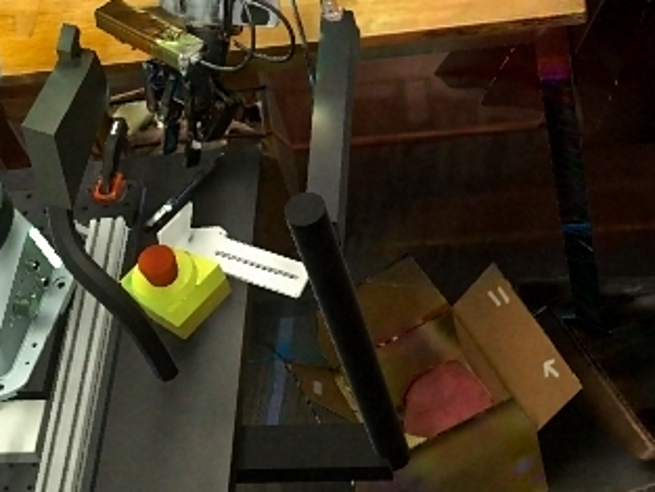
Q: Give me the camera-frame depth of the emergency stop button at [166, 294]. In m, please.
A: Around 1.56 m
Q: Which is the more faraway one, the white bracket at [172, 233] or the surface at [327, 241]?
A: The white bracket at [172, 233]
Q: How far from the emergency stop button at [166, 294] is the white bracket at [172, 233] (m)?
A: Around 0.12 m
